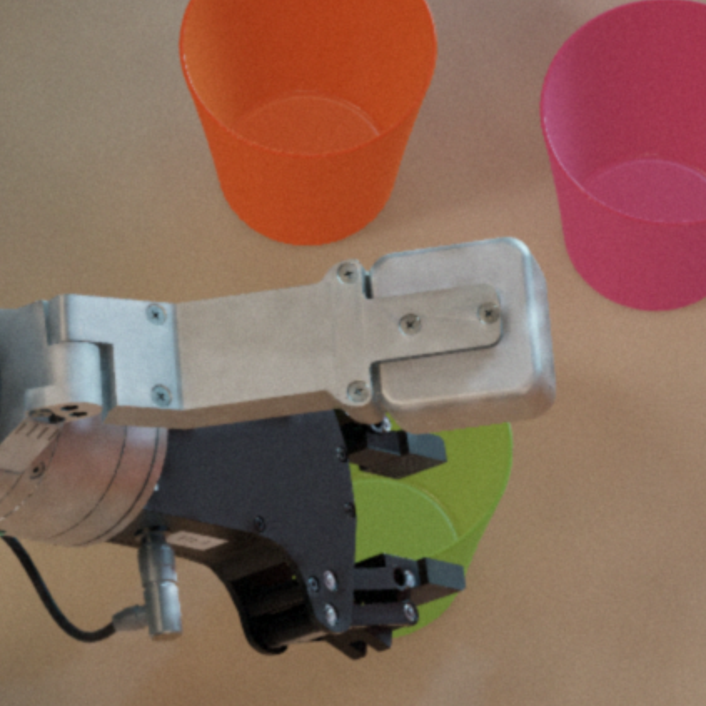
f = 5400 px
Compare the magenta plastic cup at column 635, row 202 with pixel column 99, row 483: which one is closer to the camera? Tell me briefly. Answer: pixel column 99, row 483
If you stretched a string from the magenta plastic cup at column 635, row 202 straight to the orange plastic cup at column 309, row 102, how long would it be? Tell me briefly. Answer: Around 0.11 meters, point to point.
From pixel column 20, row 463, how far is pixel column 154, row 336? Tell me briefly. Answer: Just about 0.05 meters.
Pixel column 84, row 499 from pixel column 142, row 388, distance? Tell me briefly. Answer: Roughly 0.05 meters.
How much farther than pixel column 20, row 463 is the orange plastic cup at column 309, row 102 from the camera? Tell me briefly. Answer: 0.35 meters.
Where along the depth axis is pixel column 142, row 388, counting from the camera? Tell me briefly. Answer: Pixel column 142, row 388 sits about 1.35 meters away.
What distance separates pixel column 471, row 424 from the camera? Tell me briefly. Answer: I'd estimate 1.37 meters.
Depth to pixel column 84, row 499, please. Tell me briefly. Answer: Estimated at 1.39 meters.
